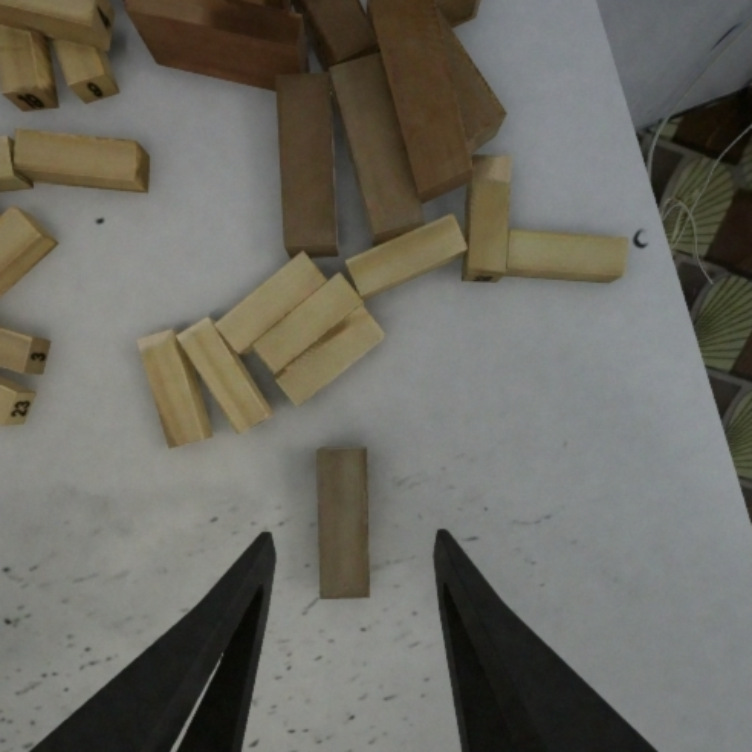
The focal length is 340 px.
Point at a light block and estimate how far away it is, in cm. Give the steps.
Position in the image: (271, 352)
Endpoints: (261, 360), (352, 287)
Size in pixels = √((352 - 261)² + (360 - 287)²) = 117 px
True size ≈ 5.1 cm
Distance = focal length × true size / size in pixels = 340 × 5.1 / 117 = 14.8 cm
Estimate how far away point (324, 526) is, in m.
0.149
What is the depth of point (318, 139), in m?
0.141
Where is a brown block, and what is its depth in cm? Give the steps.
Position in the image: (344, 547)
Endpoints: (341, 446), (344, 599)
Size in pixels = √((344 - 341)² + (599 - 446)²) = 153 px
True size ≈ 6.8 cm
Distance = focal length × true size / size in pixels = 340 × 6.8 / 153 = 15.1 cm
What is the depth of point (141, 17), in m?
0.131
